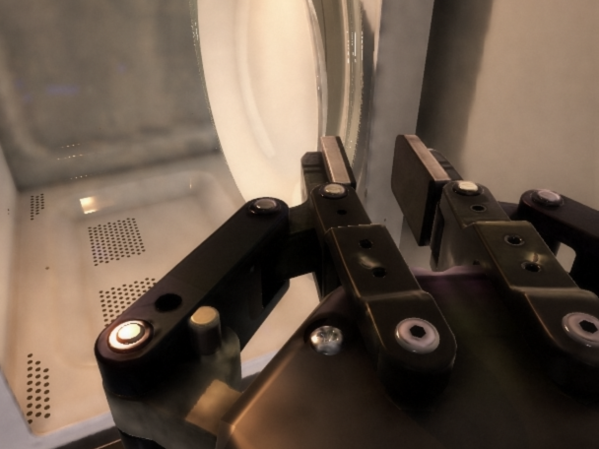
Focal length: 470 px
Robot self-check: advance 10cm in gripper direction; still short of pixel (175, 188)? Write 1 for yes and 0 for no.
1
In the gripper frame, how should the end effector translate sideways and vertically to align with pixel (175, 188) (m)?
left: 0.119m / down: 0.140m
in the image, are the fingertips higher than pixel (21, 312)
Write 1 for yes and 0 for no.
1
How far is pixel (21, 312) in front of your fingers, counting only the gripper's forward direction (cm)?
7.4cm
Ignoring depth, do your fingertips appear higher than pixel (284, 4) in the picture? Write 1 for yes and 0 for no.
0
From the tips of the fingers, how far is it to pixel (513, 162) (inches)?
3.0in
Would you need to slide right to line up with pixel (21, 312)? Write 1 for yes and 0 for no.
0
